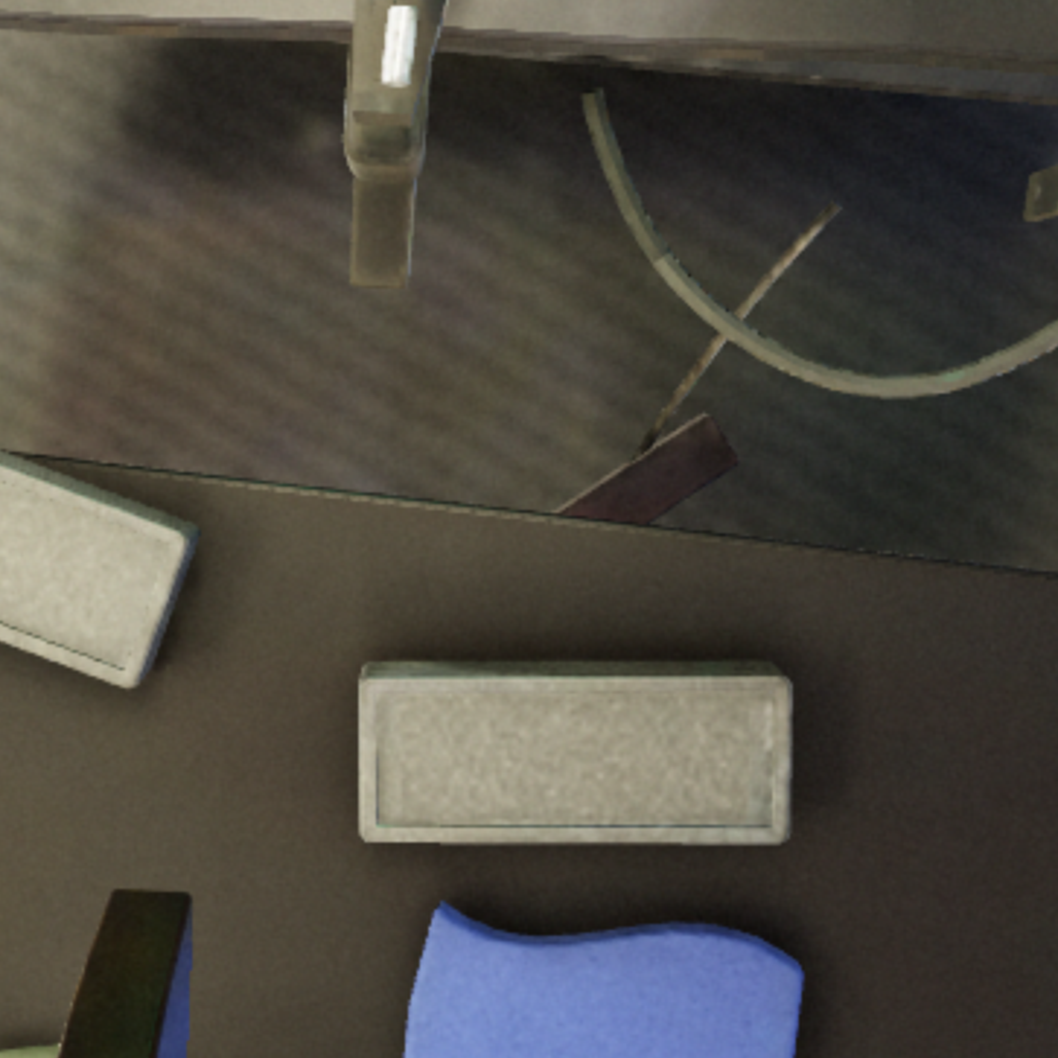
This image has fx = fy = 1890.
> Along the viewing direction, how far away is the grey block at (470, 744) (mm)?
The grey block at (470, 744) sits about 554 mm away.
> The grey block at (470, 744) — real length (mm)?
About 125 mm.
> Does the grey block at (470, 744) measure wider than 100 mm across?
No.
